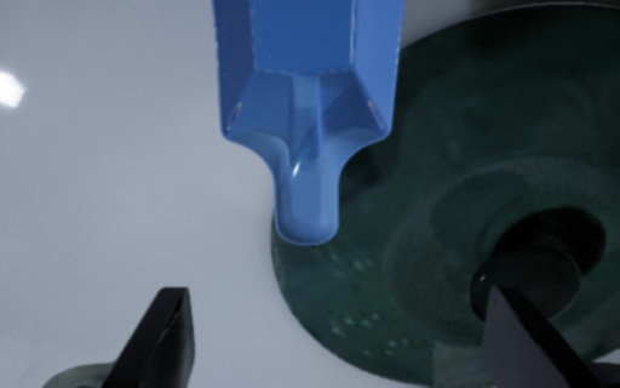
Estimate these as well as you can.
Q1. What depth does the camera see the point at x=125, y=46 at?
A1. 0.200 m.

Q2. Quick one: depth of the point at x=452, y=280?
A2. 0.259 m.

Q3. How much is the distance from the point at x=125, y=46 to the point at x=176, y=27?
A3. 0.024 m.

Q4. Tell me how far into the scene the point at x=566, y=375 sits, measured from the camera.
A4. 0.083 m.

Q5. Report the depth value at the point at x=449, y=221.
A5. 0.237 m.

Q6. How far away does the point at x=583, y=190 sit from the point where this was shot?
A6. 0.226 m.

